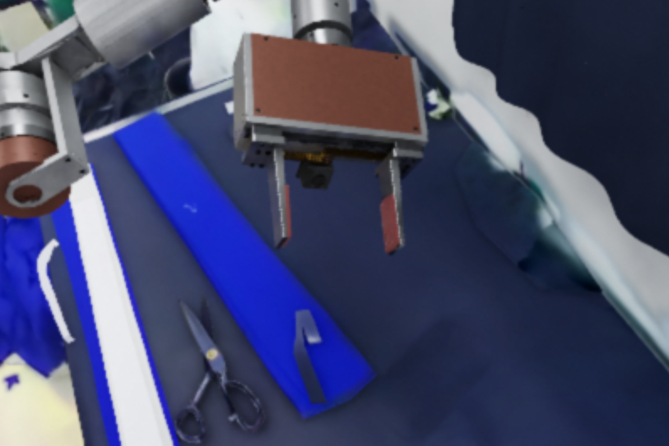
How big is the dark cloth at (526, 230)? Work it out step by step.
Physical size ~ 29.4 cm
Edges: (459, 163), (586, 291)
Apparent size = sqrt((586 - 459)**2 + (291 - 163)**2) = 180 px
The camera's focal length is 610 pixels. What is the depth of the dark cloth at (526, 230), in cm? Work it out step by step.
Distance = focal length * physical size / apparent size = 610 * 29.4 / 180 = 99.6 cm
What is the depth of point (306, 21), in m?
0.51
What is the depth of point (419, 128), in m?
0.49
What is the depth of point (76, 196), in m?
1.14
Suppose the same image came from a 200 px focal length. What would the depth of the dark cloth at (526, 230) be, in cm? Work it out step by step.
Distance = focal length * physical size / apparent size = 200 * 29.4 / 180 = 32.7 cm
